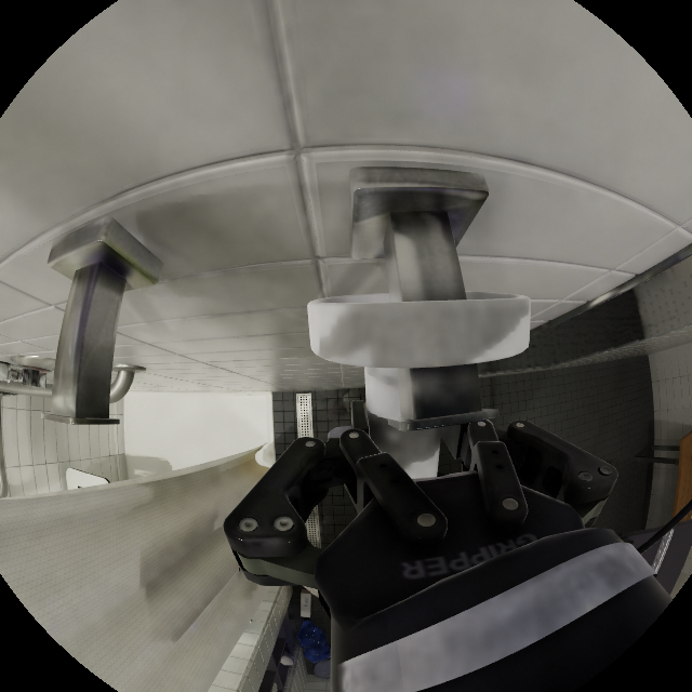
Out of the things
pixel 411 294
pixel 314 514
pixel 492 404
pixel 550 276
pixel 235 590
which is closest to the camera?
pixel 411 294

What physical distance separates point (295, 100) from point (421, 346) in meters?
0.076

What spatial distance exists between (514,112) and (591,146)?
0.038 meters

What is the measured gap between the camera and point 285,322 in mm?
256

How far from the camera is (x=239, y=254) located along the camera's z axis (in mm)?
134

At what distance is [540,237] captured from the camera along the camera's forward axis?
0.122 meters

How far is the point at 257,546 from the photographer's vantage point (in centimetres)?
6.1

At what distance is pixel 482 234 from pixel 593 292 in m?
0.183

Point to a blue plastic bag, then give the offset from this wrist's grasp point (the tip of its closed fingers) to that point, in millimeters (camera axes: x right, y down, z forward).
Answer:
[308, 643], offset (-224, 1489, 714)

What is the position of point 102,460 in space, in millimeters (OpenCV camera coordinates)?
(-1264, 591, 1012)

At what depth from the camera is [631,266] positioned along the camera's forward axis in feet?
0.453

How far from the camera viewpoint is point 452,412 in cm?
7.9

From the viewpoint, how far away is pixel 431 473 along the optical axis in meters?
0.147

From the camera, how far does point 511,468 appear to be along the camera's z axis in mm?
77

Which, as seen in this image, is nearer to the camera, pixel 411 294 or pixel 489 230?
pixel 411 294

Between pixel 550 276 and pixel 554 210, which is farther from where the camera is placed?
pixel 550 276

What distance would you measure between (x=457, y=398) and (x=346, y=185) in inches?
3.25

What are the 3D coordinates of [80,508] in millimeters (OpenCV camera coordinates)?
(-428, 262, 261)
